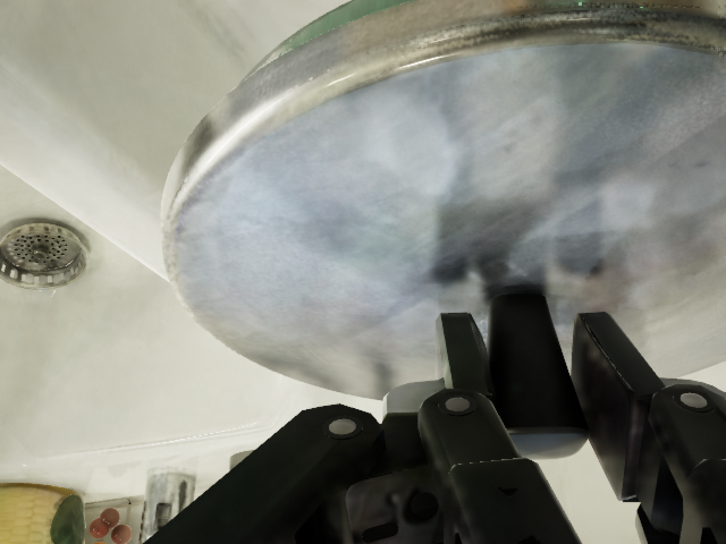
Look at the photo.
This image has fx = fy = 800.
1. I'd like the distance from the camera to the point at column 452, row 223.
roughly 14.7 centimetres
2. Roughly how far is the sink strainer at pixel column 50, row 252 from the point at column 57, row 162 in the actual scene?
roughly 41.1 centimetres
3. The sink strainer at pixel column 50, row 252 is how far from the camera?
roughly 76.3 centimetres
4. Are the camera and the point at column 39, row 235 separated by more than 50 centimetres?
yep
5. For this image, determine the depth of the point at column 35, row 467.
roughly 74.1 centimetres
